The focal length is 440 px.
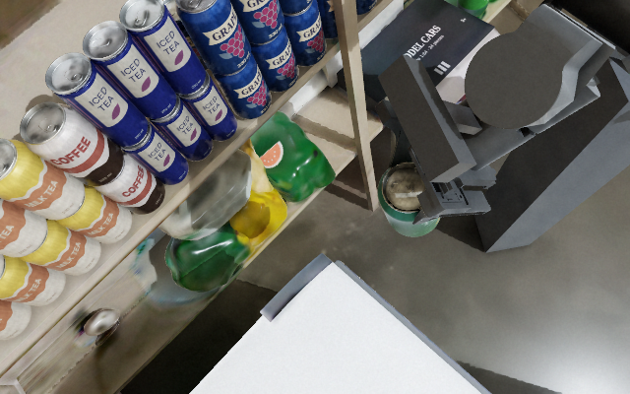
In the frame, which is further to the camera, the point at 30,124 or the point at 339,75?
the point at 339,75

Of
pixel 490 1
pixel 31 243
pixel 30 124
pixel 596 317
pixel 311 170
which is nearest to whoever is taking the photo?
pixel 30 124

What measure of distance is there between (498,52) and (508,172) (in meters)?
0.91

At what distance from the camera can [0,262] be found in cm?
55.4

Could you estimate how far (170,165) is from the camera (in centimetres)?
65.4

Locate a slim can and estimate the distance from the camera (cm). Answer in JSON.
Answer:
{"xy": [198, 142], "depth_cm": 66.8}

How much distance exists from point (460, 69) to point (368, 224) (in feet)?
2.04

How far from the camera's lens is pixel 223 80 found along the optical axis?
0.63m

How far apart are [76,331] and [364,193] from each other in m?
0.97

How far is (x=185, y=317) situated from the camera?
1.06 metres

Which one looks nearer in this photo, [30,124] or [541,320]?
[30,124]

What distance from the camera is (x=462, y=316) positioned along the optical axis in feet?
4.59

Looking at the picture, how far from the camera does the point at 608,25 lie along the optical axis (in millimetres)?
293

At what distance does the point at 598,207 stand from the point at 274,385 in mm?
1341

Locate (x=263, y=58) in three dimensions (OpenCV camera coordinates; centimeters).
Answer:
(-7.6, -20.3, 65.3)

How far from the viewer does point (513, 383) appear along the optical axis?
1315 millimetres

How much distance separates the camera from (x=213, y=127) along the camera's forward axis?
0.67 metres

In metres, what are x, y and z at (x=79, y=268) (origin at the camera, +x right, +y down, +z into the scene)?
(-0.342, 0.104, 0.646)

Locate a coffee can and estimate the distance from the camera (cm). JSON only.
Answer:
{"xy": [68, 142], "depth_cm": 49.4}
